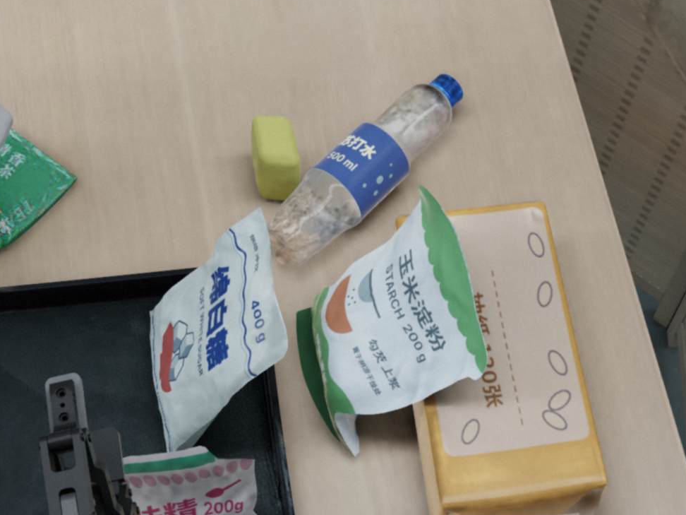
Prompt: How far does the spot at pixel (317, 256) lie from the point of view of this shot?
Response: 1.49 m

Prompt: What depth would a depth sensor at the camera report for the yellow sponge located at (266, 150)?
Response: 1.46 m

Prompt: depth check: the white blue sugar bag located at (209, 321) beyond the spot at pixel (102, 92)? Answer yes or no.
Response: no

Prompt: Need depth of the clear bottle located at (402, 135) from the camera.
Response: 1.49 m

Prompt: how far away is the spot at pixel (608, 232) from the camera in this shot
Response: 1.51 m

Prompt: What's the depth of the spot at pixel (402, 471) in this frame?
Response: 1.40 m

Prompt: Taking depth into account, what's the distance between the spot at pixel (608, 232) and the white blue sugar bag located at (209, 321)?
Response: 0.39 m

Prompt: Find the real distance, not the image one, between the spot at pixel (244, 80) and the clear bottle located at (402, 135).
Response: 0.17 m

